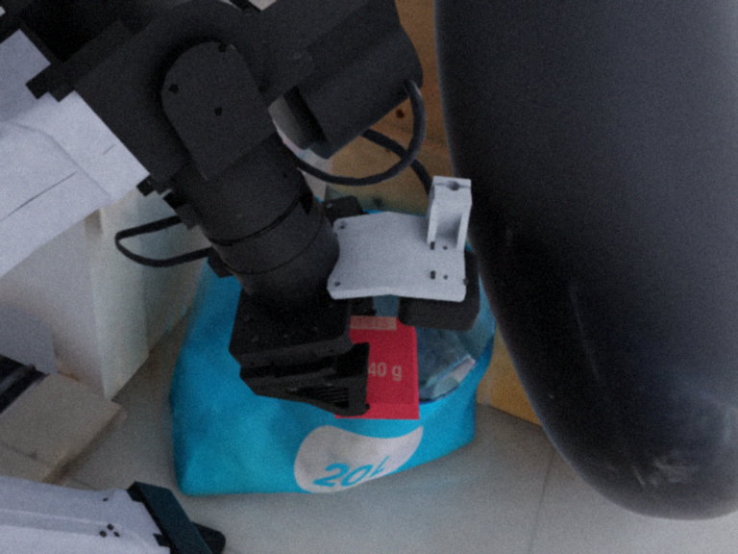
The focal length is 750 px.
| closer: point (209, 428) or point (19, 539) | point (19, 539) |
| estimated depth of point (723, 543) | 77 cm |
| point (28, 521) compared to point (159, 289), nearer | point (28, 521) |
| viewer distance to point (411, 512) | 74 cm |
